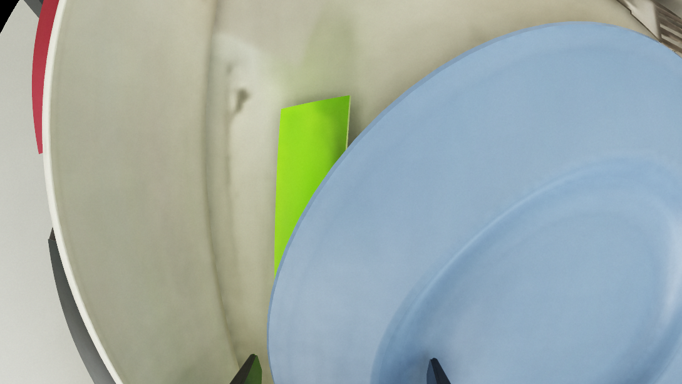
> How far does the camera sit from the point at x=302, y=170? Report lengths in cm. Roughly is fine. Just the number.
10
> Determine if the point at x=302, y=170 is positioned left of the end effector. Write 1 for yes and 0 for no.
1
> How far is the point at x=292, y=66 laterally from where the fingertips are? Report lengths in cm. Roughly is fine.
left: 2
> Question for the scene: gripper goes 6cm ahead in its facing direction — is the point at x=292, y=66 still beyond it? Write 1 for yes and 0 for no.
0
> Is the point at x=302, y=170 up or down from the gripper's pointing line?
up
